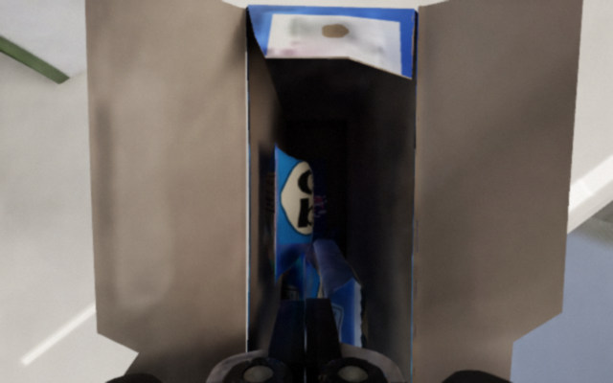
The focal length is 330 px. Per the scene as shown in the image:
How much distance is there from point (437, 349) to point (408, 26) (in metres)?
0.077

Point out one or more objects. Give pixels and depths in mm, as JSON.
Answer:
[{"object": "wrapped bar", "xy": [299, 183], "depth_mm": 111}]

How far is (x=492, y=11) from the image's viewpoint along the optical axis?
7.1 cm

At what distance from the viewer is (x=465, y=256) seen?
0.076 meters

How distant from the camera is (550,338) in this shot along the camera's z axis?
1094mm

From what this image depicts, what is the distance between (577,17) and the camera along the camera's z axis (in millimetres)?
65

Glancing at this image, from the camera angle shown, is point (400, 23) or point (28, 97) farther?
point (28, 97)

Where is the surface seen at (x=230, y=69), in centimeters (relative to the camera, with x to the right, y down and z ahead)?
(-1.8, -2.9, 7.7)

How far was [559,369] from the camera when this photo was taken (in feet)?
3.600

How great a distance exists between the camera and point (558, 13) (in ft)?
0.216

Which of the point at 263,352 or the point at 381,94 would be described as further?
the point at 381,94

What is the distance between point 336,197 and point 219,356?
0.151 meters

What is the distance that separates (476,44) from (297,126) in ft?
0.496

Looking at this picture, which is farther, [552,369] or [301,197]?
[552,369]

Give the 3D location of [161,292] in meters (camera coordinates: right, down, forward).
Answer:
(-0.031, 0.021, 0.069)

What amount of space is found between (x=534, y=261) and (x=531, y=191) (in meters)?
0.015

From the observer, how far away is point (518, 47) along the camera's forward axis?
0.069 meters

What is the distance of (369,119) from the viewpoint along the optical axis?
141 millimetres
